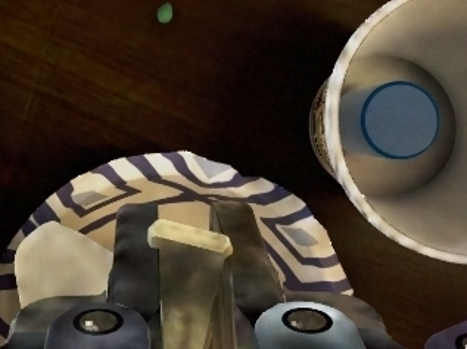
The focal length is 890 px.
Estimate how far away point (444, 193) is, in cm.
35.6
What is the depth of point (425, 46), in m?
0.351
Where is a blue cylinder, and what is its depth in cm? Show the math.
Position in the image: (376, 133)
Edge pixels: (388, 82), (388, 159)
Span in the image = 159 - 82 = 77 px
True span: about 2.7 cm
Distance = focal length * true span / span in the image = 890 * 2.7 / 77 = 31.2 cm
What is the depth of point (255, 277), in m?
0.117
